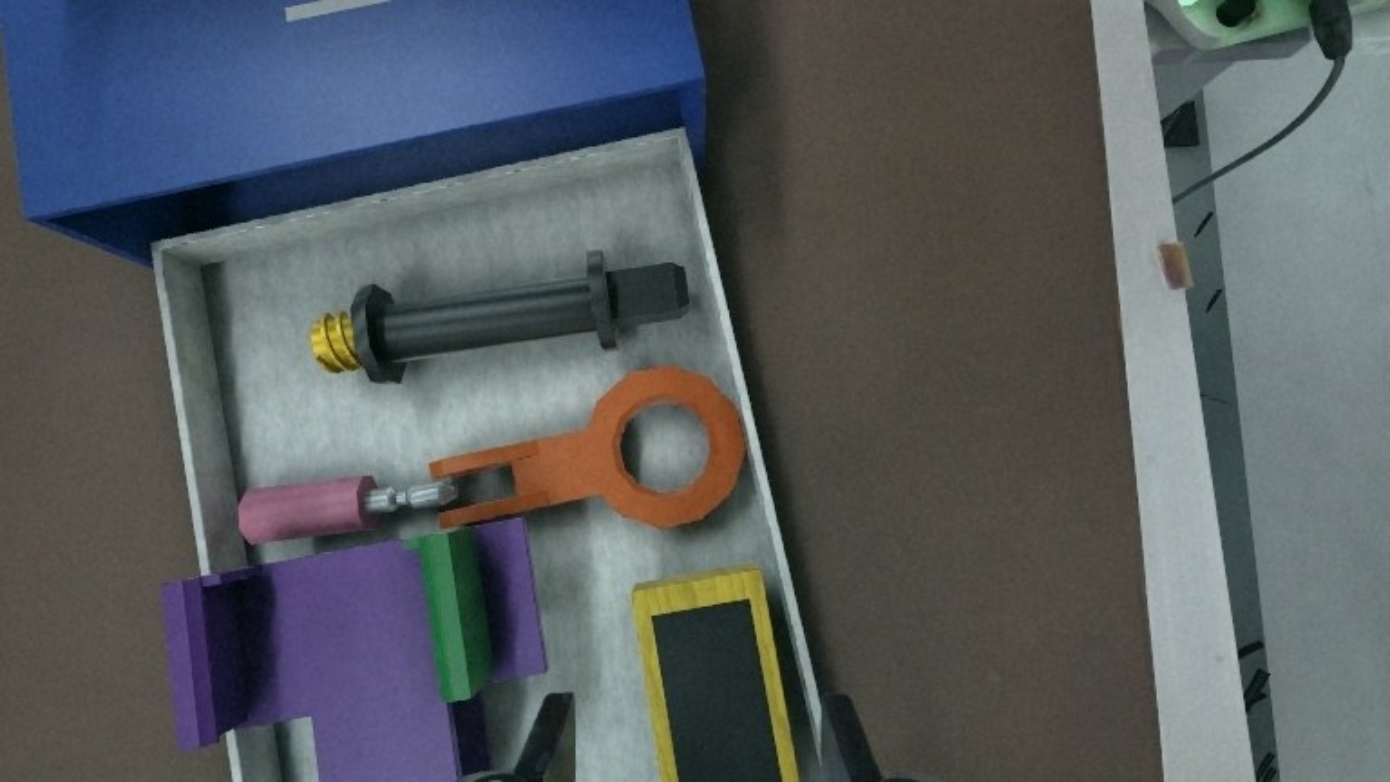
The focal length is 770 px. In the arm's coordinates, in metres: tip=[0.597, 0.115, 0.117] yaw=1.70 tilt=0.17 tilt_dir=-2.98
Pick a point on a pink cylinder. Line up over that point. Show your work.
Pink cylinder: pixel (304, 518)
Where the gripper would land: (697, 666)
Offset right in the image ≈ -0.127 m
Offset up in the image ≈ 0.043 m
Image right, in the arm's axes = (cos(yaw), sin(yaw)) = (cos(1.70), sin(1.70)) = (-0.129, 0.992)
Image up, in the arm's axes = (-sin(yaw), cos(yaw)) = (-0.992, -0.129)
Move = offset right × image right + offset up × image up = -0.127 × (-0.129, 0.992) + 0.043 × (-0.992, -0.129) = (-0.026, -0.132) m
Goal = tip + move = (0.597, 0.115) + (-0.026, -0.132) = (0.571, -0.017) m
Length of the move = √((-0.026)² + (-0.132)²) = 0.135 m
Lined up to begin with (within 0.02 m)? 0.135 ≥ 0.02, so no
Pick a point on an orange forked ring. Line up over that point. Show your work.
Orange forked ring: pixel (551, 482)
Where the gripper would land: (697, 666)
Offset right in the image ≈ -0.047 m
Offset up in the image ≈ 0.055 m
Image right, in the arm's axes = (cos(yaw), sin(yaw)) = (cos(1.70), sin(1.70)) = (-0.129, 0.992)
Image up, in the arm's axes = (-sin(yaw), cos(yaw)) = (-0.992, -0.129)
Move = offset right × image right + offset up × image up = -0.047 × (-0.129, 0.992) + 0.055 × (-0.992, -0.129) = (-0.048, -0.054) m
Goal = tip + move = (0.597, 0.115) + (-0.048, -0.054) = (0.549, 0.061) m
Length of the move = √((-0.048)² + (-0.054)²) = 0.072 m
Lined up to begin with (within 0.02 m)? 0.072 ≥ 0.02, so no
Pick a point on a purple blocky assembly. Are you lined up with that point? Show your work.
Purple blocky assembly: pixel (424, 641)
Where the gripper would land: (697, 666)
Offset right in the image ≈ -0.081 m
Offset up in the image ≈ 0.007 m
Image right, in the arm's axes = (cos(yaw), sin(yaw)) = (cos(1.70), sin(1.70)) = (-0.129, 0.992)
Image up, in the arm's axes = (-sin(yaw), cos(yaw)) = (-0.992, -0.129)
Move = offset right × image right + offset up × image up = -0.081 × (-0.129, 0.992) + 0.007 × (-0.992, -0.129) = (0.004, -0.081) m
Goal = tip + move = (0.597, 0.115) + (0.004, -0.081) = (0.601, 0.034) m
Length of the move = √(0.004² + (-0.081)²) = 0.081 m
Lined up (within 0.02 m)? 0.081 ≥ 0.02, so no
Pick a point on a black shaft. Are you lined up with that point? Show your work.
Black shaft: pixel (495, 312)
Where the gripper would land: (697, 666)
Offset right in the image ≈ -0.065 m
Offset up in the image ≈ 0.108 m
Image right, in the arm's axes = (cos(yaw), sin(yaw)) = (cos(1.70), sin(1.70)) = (-0.129, 0.992)
Image up, in the arm's axes = (-sin(yaw), cos(yaw)) = (-0.992, -0.129)
Move = offset right × image right + offset up × image up = -0.065 × (-0.129, 0.992) + 0.108 × (-0.992, -0.129) = (-0.099, -0.078) m
Goal = tip + move = (0.597, 0.115) + (-0.099, -0.078) = (0.498, 0.037) m
Length of the move = √((-0.099)² + (-0.078)²) = 0.126 m
Lined up (within 0.02 m)? 0.126 ≥ 0.02, so no
